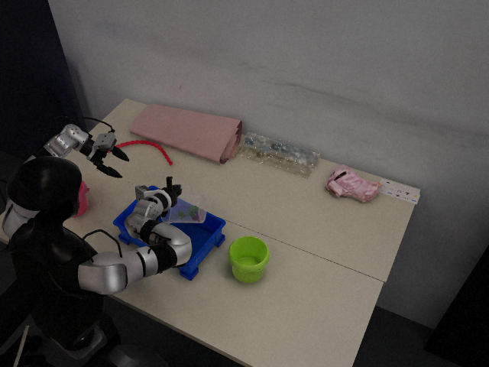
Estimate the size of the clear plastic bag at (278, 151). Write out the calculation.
Real size ≈ 30.3 cm
Edge pixels: (241, 140), (320, 164)
Apparent size = sqrt((320 - 241)^2 + (164 - 140)^2) = 83 px
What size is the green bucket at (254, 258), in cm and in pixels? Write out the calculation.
Real size ≈ 13.2 cm
Edge pixels: (242, 237), (258, 280)
Apparent size = sqrt((258 - 242)^2 + (280 - 237)^2) = 46 px
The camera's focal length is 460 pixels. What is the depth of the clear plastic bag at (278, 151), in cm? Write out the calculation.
Distance = focal length * real size / apparent size = 460 * 30.3 / 83 = 167.9 cm
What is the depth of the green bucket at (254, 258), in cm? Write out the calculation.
Distance = focal length * real size / apparent size = 460 * 13.2 / 46 = 132.0 cm
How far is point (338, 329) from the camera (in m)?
1.227
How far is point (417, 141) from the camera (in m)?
1.429
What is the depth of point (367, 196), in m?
1.481
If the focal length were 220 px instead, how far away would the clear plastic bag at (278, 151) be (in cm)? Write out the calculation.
Distance = focal length * real size / apparent size = 220 * 30.3 / 83 = 80.3 cm
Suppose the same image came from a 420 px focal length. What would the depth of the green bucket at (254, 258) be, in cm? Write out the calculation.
Distance = focal length * real size / apparent size = 420 * 13.2 / 46 = 120.5 cm
